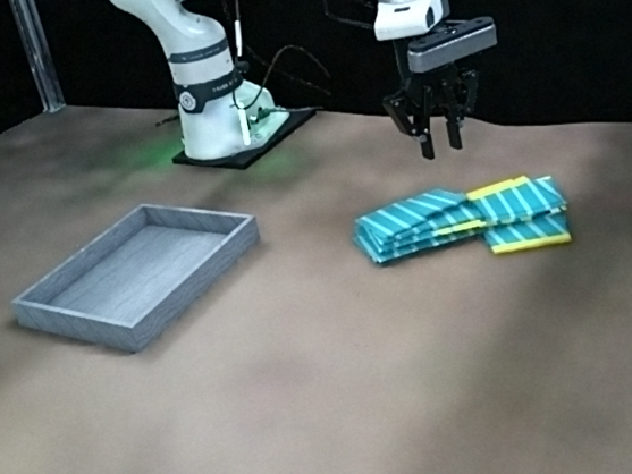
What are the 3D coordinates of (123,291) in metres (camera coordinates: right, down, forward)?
(-0.272, 0.077, 1.198)

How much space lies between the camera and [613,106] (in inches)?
54.26

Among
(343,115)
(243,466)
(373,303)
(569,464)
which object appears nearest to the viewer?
(569,464)

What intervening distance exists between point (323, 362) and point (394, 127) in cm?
67.3

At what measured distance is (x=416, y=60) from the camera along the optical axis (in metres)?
1.011

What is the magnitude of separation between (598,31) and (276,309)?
685mm

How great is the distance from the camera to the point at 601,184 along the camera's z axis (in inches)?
48.17

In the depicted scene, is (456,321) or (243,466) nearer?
(243,466)

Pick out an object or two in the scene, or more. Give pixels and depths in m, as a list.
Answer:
- box [149, 280]: 1.212 m

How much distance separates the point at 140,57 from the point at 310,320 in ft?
3.297

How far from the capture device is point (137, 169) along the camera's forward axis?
1.602m

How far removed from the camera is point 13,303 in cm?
115.8

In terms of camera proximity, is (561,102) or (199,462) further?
(561,102)

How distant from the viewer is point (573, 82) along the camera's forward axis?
1383 millimetres

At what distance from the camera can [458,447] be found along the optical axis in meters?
0.834

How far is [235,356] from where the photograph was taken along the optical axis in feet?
3.362

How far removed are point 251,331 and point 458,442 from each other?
1.059 ft

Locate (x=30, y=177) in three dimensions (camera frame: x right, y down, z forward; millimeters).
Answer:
(-572, -119, 1672)
